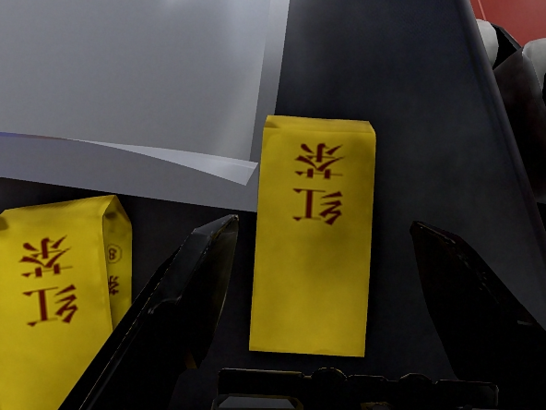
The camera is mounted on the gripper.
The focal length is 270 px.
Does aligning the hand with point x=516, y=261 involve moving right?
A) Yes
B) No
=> A
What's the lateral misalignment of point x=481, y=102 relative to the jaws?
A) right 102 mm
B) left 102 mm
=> A
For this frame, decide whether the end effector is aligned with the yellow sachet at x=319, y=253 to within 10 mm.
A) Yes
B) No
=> B
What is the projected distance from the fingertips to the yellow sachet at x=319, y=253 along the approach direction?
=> 13 mm.
